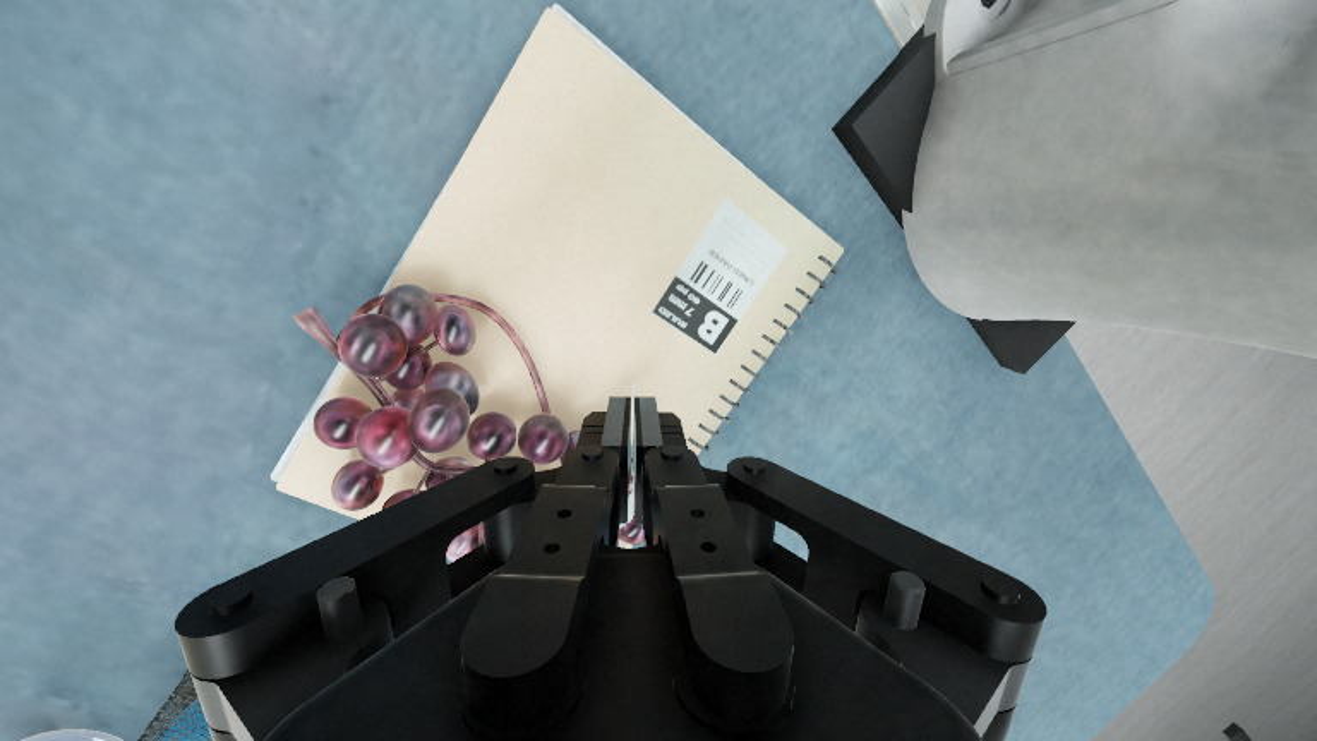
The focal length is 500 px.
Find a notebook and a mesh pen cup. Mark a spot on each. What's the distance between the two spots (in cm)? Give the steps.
Notebook: at (686, 234), depth: about 20.6 cm
Mesh pen cup: at (177, 692), depth: about 20.1 cm
Gap in the image plane: about 27.4 cm
Depth gap = 20.6 - 20.1 = 0.5 cm
Total distance = sqrt(gap in the image plane^2 + depth gap^2) = sqrt(27.4^2 + 0.5^2) = 27.4 cm
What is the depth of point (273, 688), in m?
0.067
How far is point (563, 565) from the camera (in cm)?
7.3
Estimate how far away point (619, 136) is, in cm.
18.7
